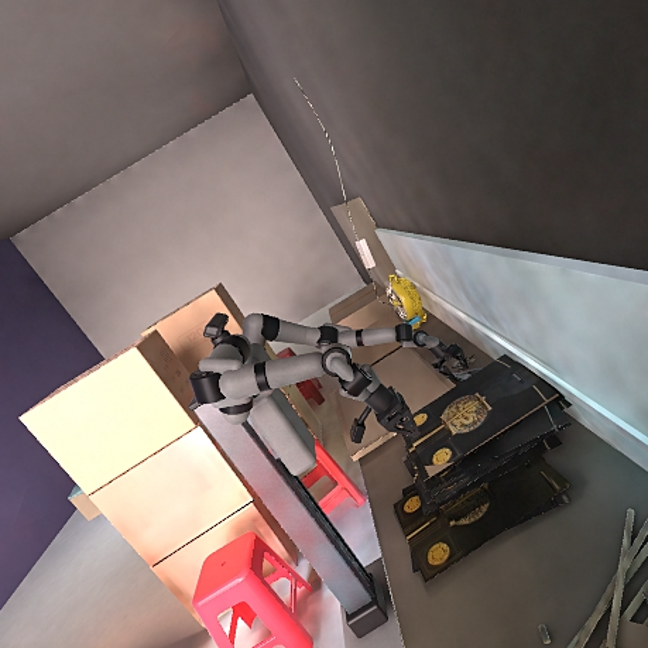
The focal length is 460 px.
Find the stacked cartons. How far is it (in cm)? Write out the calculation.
Pixel: (99, 435)
Edges: (88, 370), (145, 460)
Span in pixels = √((145 - 88)² + (460 - 370)²) = 107 px
Physical span ≈ 49.3 cm
Distance from the camera = focal length × physical span / span in pixels = 460 × 49.3 / 107 = 211.9 cm
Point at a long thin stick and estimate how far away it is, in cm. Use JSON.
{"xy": [583, 638], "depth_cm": 71.0}
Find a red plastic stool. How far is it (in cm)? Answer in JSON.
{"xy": [249, 589], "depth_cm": 183.2}
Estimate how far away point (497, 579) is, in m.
0.898
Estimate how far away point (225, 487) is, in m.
2.242
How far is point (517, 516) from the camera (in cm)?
99.2
